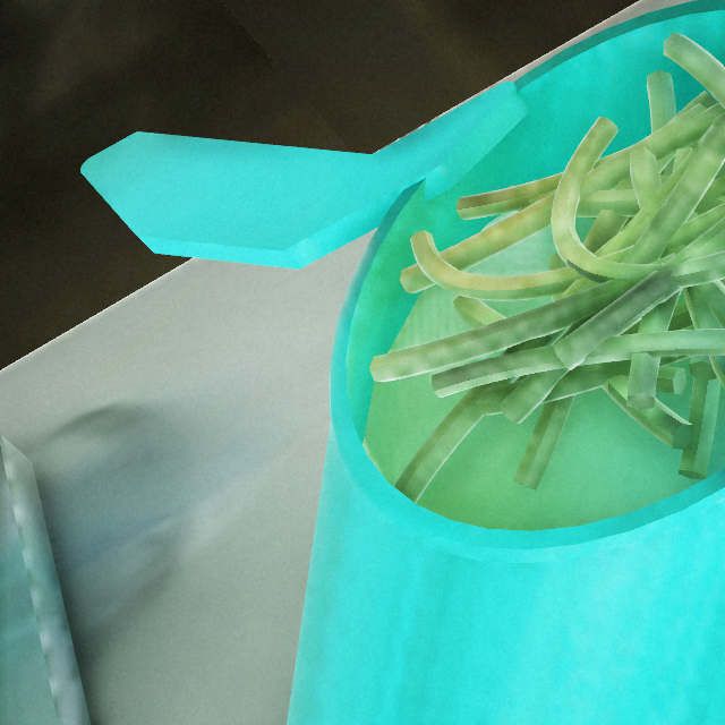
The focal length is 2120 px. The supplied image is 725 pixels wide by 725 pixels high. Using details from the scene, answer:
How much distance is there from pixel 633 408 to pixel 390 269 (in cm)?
9.7

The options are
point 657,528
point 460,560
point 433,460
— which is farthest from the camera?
point 433,460

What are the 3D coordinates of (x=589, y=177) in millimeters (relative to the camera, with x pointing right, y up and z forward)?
(47, 39, 443)

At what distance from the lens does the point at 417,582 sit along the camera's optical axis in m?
0.425

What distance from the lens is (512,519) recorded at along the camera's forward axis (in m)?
0.431

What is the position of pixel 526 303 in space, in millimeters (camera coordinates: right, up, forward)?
(36, 13, 464)

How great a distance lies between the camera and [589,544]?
0.387m

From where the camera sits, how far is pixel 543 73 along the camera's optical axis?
0.476 m

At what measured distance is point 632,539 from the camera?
0.384 metres

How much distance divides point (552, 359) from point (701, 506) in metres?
0.052

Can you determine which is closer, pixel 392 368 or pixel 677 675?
pixel 677 675

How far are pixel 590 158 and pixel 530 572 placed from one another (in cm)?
9.6

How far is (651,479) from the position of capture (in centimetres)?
41.6

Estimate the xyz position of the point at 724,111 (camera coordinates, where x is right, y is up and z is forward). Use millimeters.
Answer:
(74, 52, 436)

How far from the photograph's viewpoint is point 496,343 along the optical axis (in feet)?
1.402

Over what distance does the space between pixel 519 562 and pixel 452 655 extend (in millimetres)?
38

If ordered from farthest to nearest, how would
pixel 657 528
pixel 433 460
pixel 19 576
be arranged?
pixel 19 576 > pixel 433 460 > pixel 657 528

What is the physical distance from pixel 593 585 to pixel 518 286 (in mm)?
70

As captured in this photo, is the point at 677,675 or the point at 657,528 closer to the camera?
the point at 657,528

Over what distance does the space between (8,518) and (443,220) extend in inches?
9.40

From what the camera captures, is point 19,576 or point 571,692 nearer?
point 571,692

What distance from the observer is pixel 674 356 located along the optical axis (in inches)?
15.82

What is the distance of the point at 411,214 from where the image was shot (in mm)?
480
